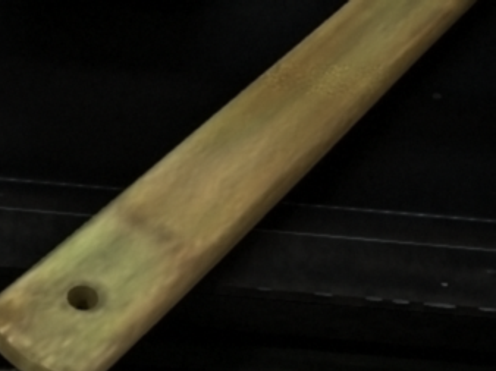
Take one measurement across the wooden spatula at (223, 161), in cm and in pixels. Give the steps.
Real size ≈ 2.4 cm
Edges: (195, 131), (269, 209)
Apparent size = √((269 − 195)² + (209 − 131)²) = 108 px
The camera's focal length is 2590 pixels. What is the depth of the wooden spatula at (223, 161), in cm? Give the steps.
Depth = focal length × real size / apparent size = 2590 × 2.4 / 108 = 57.6 cm
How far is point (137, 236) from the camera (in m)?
0.526
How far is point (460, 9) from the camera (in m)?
0.577
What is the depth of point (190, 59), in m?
0.572
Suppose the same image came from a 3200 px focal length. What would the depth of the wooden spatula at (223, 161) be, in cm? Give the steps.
Depth = focal length × real size / apparent size = 3200 × 2.4 / 108 = 71.1 cm
